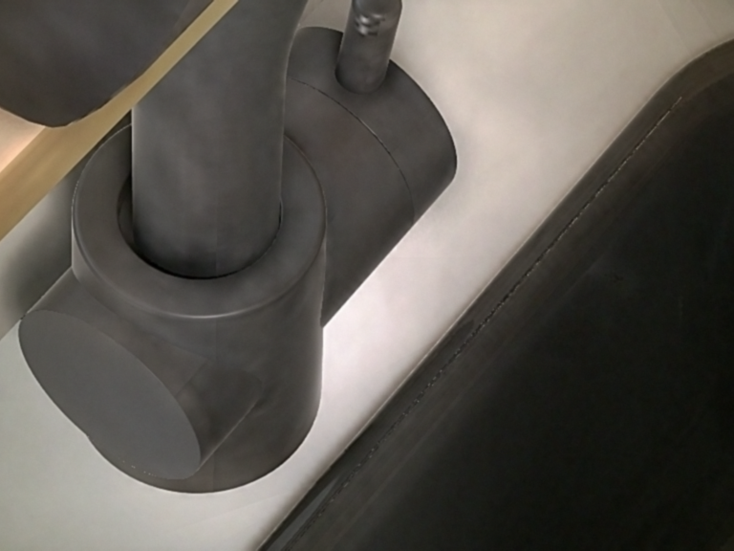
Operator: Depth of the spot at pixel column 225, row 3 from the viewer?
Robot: 271 millimeters
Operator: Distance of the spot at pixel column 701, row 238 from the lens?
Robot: 591 millimeters
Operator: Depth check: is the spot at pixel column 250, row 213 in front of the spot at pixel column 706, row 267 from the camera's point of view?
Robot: Yep
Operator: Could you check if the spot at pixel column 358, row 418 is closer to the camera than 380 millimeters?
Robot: Nope
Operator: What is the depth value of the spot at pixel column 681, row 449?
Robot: 611 millimeters
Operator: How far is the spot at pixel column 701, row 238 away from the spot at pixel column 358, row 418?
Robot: 73 millimeters
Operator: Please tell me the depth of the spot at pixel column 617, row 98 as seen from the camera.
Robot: 583 millimeters
